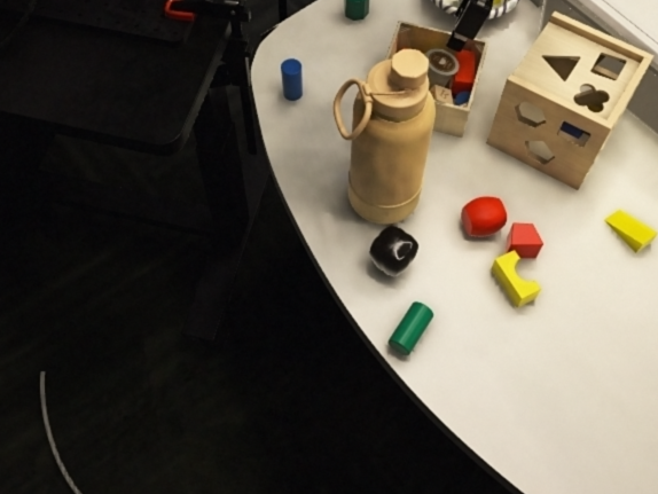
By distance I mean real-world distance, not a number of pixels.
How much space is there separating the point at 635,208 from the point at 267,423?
92.3 cm

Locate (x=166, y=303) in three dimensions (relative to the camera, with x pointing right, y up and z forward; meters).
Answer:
(-0.371, -0.128, 1.760)

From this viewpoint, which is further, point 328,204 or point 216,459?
point 216,459

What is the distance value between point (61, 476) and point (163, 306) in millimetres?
409

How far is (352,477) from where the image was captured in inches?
62.36

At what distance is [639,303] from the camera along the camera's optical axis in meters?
0.954

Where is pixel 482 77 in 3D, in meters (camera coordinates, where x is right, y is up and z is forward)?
(0.226, 0.251, 1.119)

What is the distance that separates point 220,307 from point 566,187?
2.805 feet

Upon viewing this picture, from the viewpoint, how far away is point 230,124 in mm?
1419

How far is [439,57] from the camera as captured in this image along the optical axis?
105.9 centimetres

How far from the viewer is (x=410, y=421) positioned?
163.7 cm

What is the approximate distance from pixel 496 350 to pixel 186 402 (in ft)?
2.993

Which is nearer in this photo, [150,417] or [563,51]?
[563,51]

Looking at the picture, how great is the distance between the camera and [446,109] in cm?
102.4

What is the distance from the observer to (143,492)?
5.150ft

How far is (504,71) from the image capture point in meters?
1.125

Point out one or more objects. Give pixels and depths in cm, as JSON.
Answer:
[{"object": "wooden shape sorter cube", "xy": [529, 100], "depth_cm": 94.6}, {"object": "beige water bottle", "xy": [396, 196], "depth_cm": 93.8}, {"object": "plastic bin", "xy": [653, 103], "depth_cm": 103.0}, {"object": "blue cylinder block", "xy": [290, 80], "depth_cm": 105.7}]

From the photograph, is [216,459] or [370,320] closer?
[370,320]
